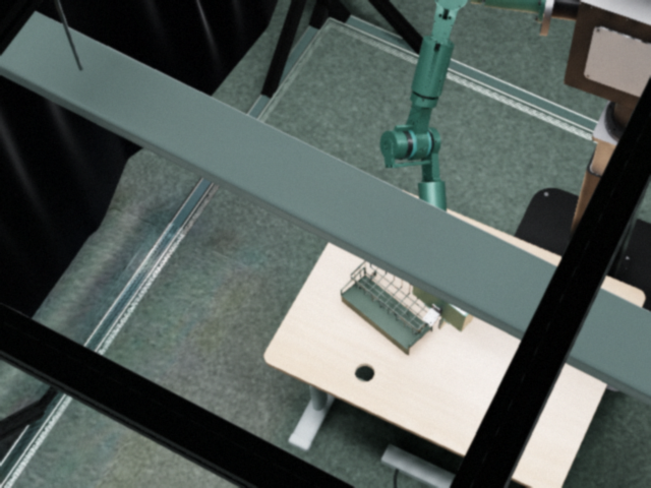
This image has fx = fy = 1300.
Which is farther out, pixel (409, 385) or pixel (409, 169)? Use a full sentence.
Of pixel (409, 385) and pixel (409, 169), the more distant from the viewpoint is pixel (409, 169).
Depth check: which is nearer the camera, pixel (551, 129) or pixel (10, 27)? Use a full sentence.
When pixel (551, 129) and pixel (10, 27) are compared by distance to the camera, the closer is pixel (10, 27).
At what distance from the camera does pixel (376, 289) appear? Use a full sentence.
From the lens, pixel (376, 289) is about 3.30 m away.
